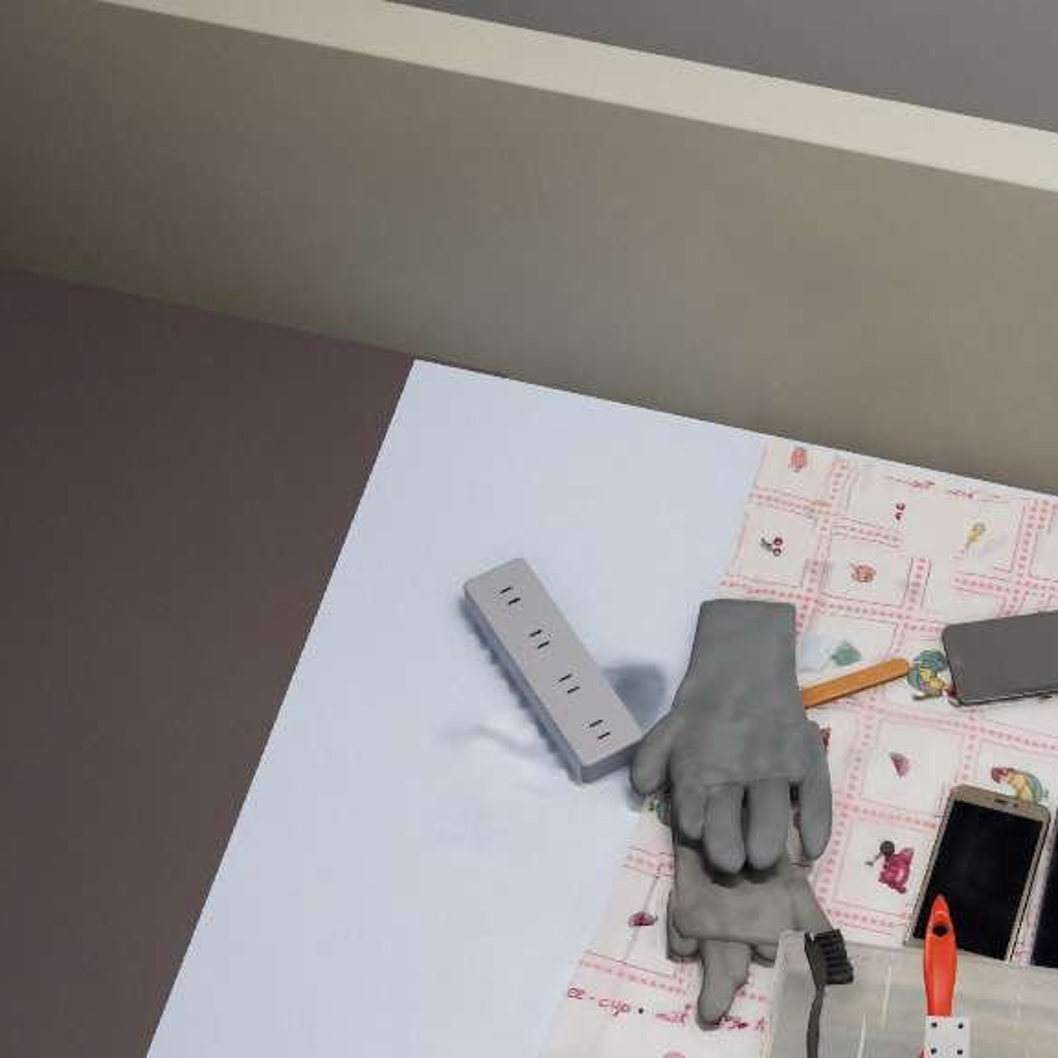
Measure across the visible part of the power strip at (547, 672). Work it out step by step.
True span ≈ 5.5 cm
Opposite edges: (521, 690), (584, 648)
Span in the image = sqrt((584 - 521)^2 + (690 - 648)^2) = 76 px
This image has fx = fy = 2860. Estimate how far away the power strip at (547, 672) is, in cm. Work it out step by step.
Depth = focal length * true span / span in the image = 2860 * 5.5 / 76 = 207.0 cm
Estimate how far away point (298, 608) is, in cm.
215.5
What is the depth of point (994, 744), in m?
2.090
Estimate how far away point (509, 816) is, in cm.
205.0
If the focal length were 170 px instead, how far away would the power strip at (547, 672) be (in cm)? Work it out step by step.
Depth = focal length * true span / span in the image = 170 * 5.5 / 76 = 12.3 cm
